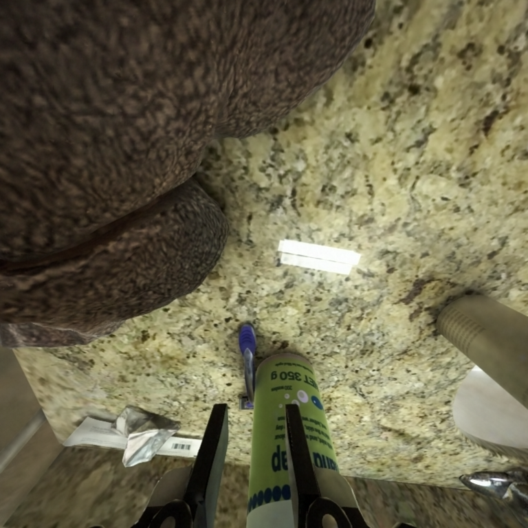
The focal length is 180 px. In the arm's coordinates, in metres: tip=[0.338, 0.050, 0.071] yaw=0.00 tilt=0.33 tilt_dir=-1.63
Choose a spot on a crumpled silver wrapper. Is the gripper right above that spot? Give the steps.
Crumpled silver wrapper: pixel (146, 443)
Going straight down, the gripper lands at: (261, 309)
Error right in the image ≈ -0.152 m
Error up in the image ≈ -0.198 m
Image right, in the arm's axes = (cos(yaw), sin(yaw)) = (cos(0.00), sin(0.00)) = (1.000, 0.000)
Image up, in the arm's axes = (-sin(yaw), cos(yaw)) = (0.000, 1.000)
Move = error right × image right + error up × image up = -0.152 × (1.000, 0.000) + (-0.198) × (0.000, 1.000) = (-0.152, -0.198) m
New position = tip + move = (0.338, 0.050) + (-0.152, -0.198) = (0.186, -0.148) m
Distance to move = √((-0.152)² + (-0.198)²) = 0.250 m
Lined up (within 0.02 m)? 0.250 ≥ 0.02, so no
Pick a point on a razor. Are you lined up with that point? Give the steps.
Razor: pixel (245, 401)
Going straight down, the gripper lands at: (261, 309)
Error right in the image ≈ -0.020 m
Error up in the image ≈ -0.129 m
Image right, in the arm's axes = (cos(yaw), sin(yaw)) = (cos(0.00), sin(0.00)) = (1.000, 0.000)
Image up, in the arm's axes = (-sin(yaw), cos(yaw)) = (0.000, 1.000)
Move = error right × image right + error up × image up = -0.020 × (1.000, 0.000) + (-0.129) × (0.000, 1.000) = (-0.020, -0.129) m
New position = tip + move = (0.338, 0.050) + (-0.020, -0.129) = (0.318, -0.079) m
Distance to move = √((-0.020)² + (-0.129)²) = 0.131 m
Lined up (within 0.02 m)? 0.131 ≥ 0.02, so no
